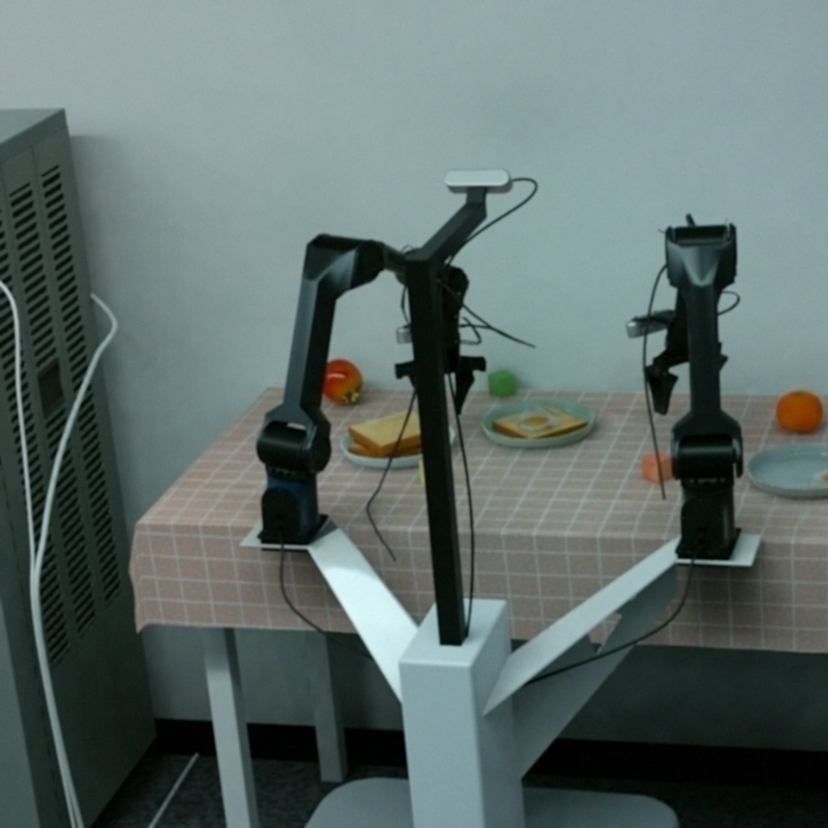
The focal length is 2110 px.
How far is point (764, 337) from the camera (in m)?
3.475
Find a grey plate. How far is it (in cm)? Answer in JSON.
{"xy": [774, 462], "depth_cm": 320.3}
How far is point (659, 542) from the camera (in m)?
2.984
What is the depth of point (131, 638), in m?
3.789
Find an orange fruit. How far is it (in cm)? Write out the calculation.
Position in the image: (808, 417)
Edges: (775, 410), (823, 410)
Apparent size = 823 - 775 = 48 px
True size ≈ 7.5 cm
Depth = focal length · true size / apparent size = 2110 · 7.5 / 48 = 329.7 cm
